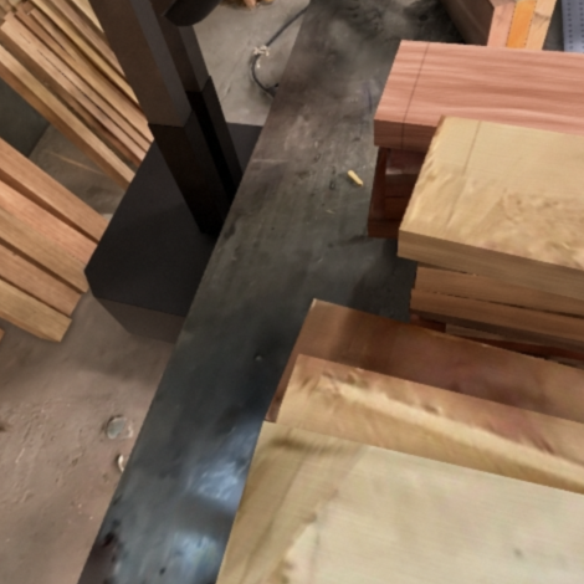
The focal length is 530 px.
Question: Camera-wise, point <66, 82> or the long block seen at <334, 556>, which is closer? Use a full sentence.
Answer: When point <66, 82> and the long block seen at <334, 556> are compared by distance to the camera, the closer is the long block seen at <334, 556>.

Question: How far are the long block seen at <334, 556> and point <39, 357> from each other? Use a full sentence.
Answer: The long block seen at <334, 556> and point <39, 357> are 150.5 centimetres apart.

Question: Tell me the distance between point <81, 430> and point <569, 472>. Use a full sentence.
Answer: As the crow flies, point <81, 430> to point <569, 472> is 136.4 centimetres.

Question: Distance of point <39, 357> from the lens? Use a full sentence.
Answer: In camera coordinates, point <39, 357> has a depth of 151.8 centimetres.

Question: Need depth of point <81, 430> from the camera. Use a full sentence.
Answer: Point <81, 430> has a depth from the camera of 138.4 centimetres.

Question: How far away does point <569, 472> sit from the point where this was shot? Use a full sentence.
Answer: Point <569, 472> sits 24.1 centimetres from the camera.

